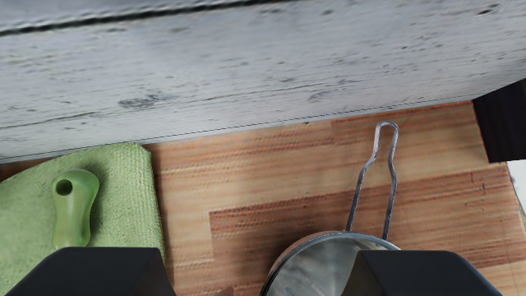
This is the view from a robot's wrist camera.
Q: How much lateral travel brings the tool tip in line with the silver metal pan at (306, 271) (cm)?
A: Right 3.0 centimeters
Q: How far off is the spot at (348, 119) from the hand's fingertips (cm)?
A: Approximately 12.4 centimeters
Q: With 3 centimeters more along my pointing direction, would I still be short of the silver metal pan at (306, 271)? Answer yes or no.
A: No
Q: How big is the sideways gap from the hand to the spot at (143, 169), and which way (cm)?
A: Left 7.2 centimeters
